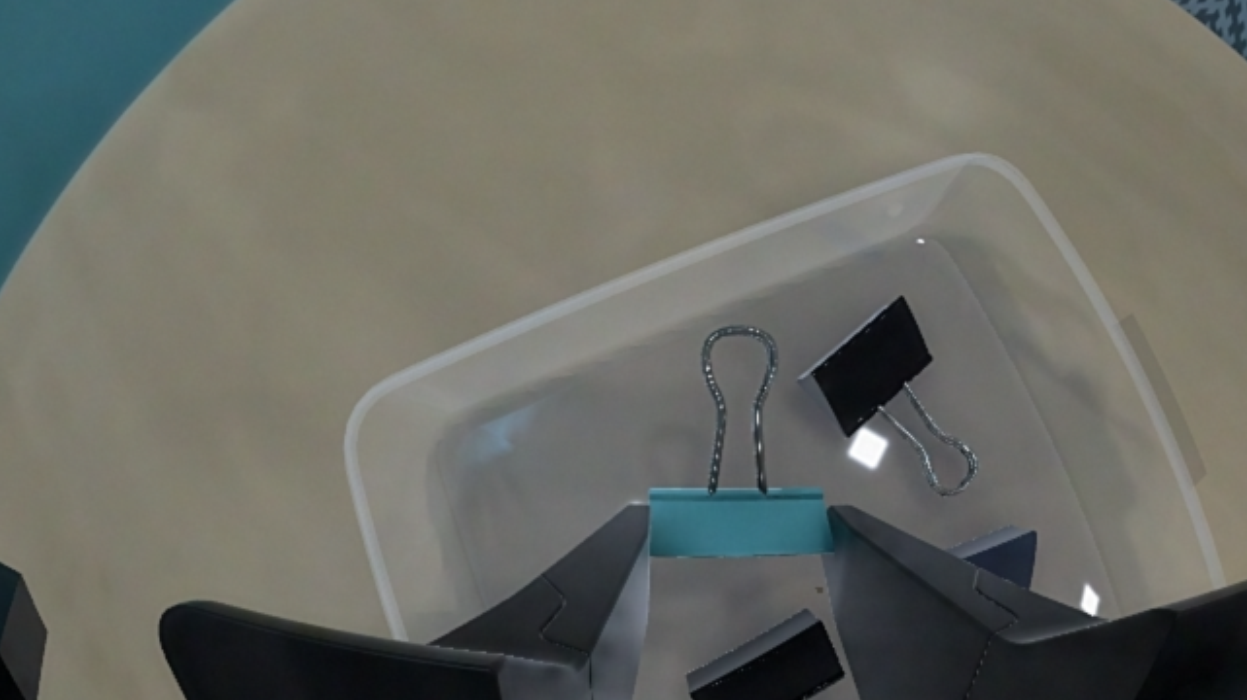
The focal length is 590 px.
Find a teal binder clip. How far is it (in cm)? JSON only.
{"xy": [681, 520], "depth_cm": 9.9}
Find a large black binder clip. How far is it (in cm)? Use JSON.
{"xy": [855, 384], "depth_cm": 13.4}
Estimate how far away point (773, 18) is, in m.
0.191
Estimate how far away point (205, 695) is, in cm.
3.3
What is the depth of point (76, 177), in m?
0.228
